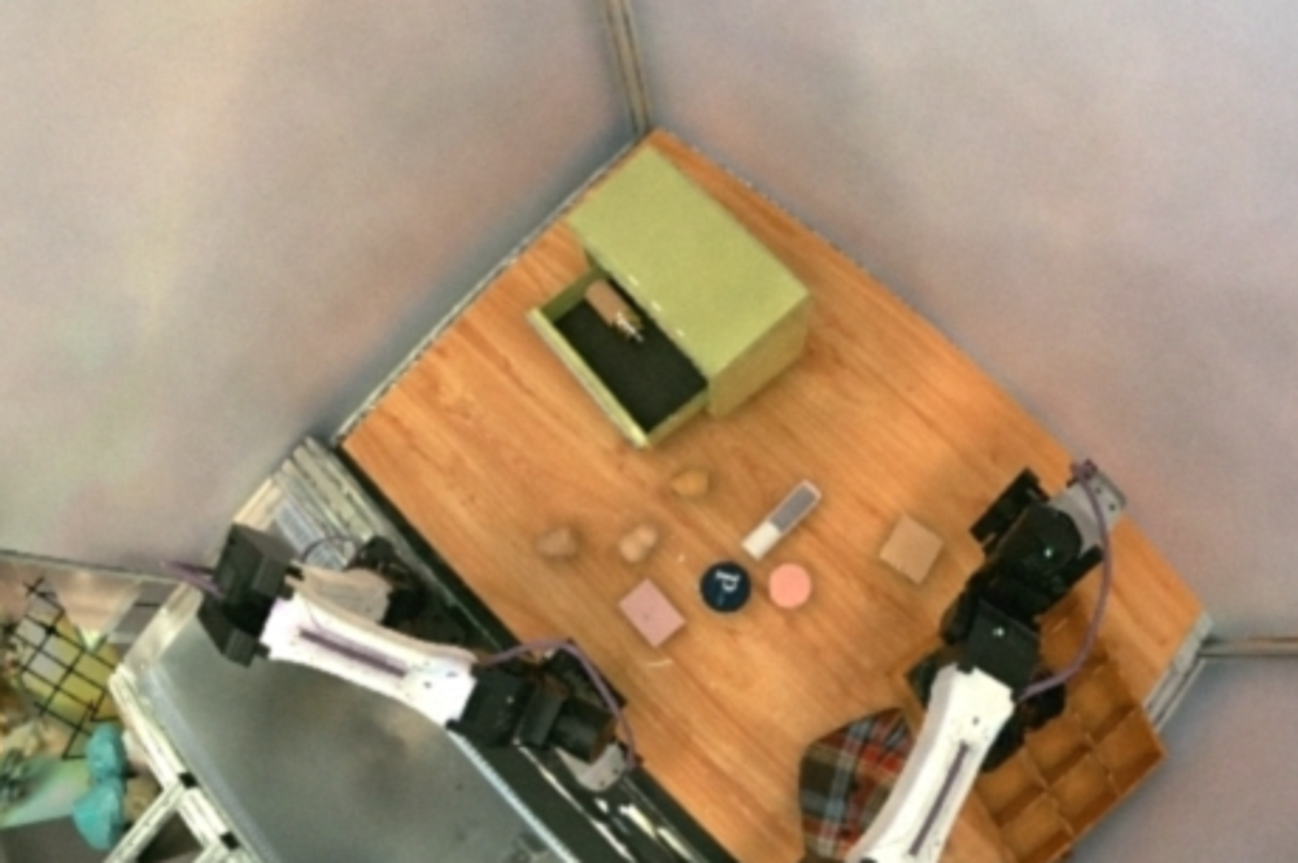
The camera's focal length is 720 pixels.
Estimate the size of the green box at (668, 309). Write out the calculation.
Physical span ≈ 32.1 cm
Opposite edges: (578, 206), (747, 399)
Span in the image = √((747 − 578)² + (399 − 206)²) = 257 px
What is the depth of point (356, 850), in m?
0.943
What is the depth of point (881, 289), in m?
0.901
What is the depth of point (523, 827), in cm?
89.7
